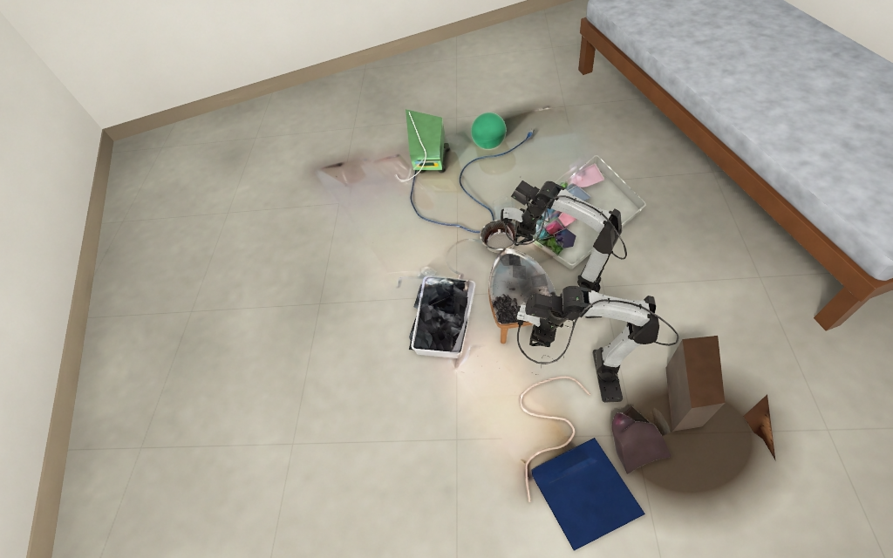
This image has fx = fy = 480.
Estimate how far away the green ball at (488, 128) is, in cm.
228.3
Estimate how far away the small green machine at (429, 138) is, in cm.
264.0
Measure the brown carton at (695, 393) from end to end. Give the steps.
True span ≈ 29.8 cm
Edges: (690, 338), (699, 427)
Span in pixels = √((699 - 690)² + (427 - 338)²) = 89 px
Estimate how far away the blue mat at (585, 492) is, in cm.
154.0
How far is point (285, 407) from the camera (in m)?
1.823
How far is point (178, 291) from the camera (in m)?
2.226
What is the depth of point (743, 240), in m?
1.988
